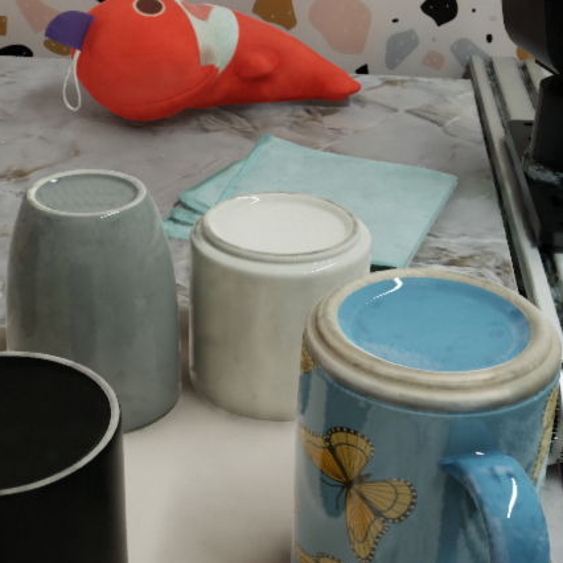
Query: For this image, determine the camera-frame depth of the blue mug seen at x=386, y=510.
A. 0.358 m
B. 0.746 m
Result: A
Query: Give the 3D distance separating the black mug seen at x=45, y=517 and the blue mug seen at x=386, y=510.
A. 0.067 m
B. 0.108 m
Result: B
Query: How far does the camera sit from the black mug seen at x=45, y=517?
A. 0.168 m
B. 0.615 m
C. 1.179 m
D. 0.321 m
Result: D
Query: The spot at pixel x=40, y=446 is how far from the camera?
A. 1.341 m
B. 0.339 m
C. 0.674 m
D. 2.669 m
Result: B
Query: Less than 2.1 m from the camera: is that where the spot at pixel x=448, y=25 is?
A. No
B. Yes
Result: B
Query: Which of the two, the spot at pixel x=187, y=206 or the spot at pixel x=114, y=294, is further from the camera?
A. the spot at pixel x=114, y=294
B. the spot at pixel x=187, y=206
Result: B
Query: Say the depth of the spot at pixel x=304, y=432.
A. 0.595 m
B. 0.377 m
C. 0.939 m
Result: B
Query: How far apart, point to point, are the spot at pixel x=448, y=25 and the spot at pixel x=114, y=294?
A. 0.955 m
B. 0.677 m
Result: B
